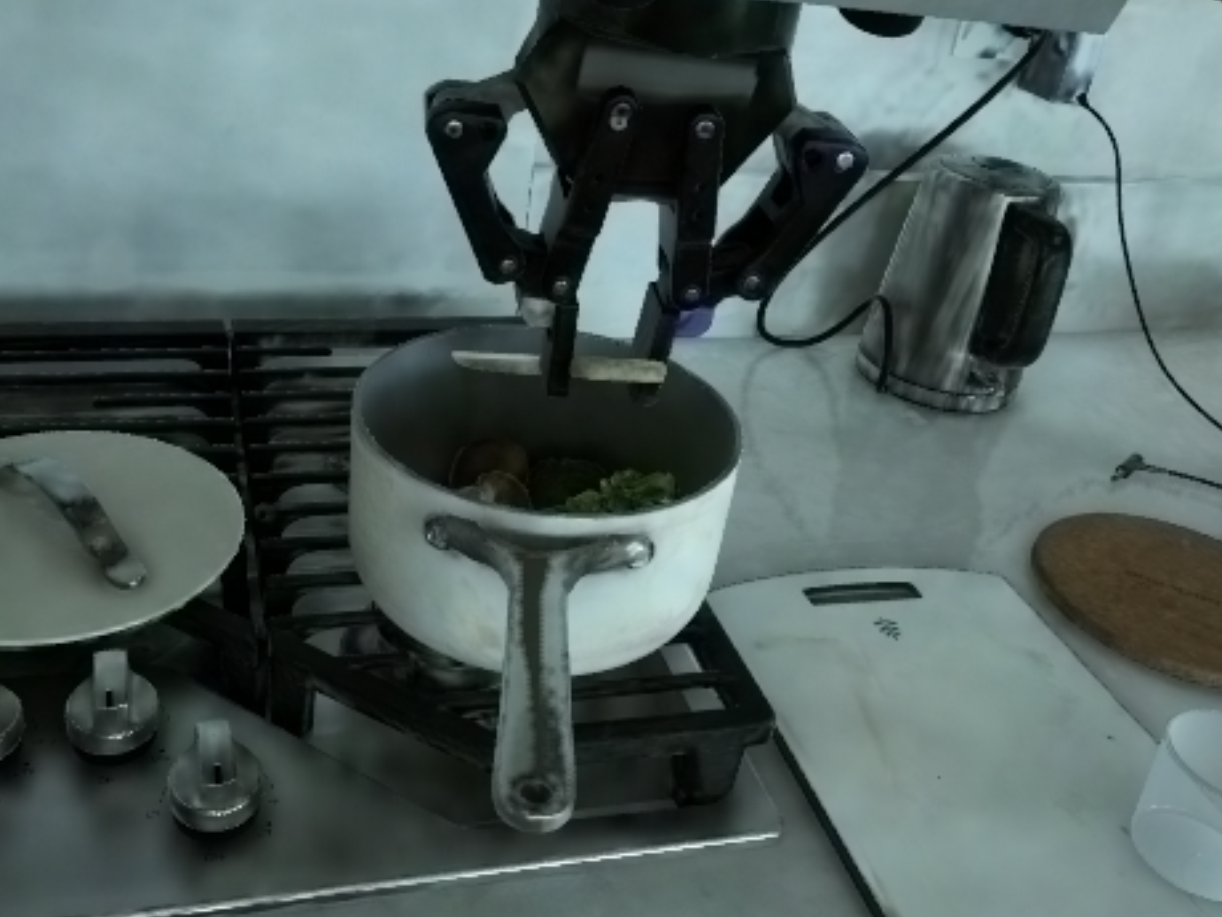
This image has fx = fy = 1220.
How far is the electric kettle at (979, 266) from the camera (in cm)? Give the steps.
Physical size ≈ 19.3 cm
Edge pixels: (938, 390), (1014, 162)
Size in the image = √((1014 − 938)² + (390 − 162)²) = 240 px
Depth = focal length × physical size / size in the image = 1220 × 19.3 / 240 = 98.1 cm
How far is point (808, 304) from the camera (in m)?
1.124
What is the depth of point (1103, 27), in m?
0.267
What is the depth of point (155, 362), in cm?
95.0
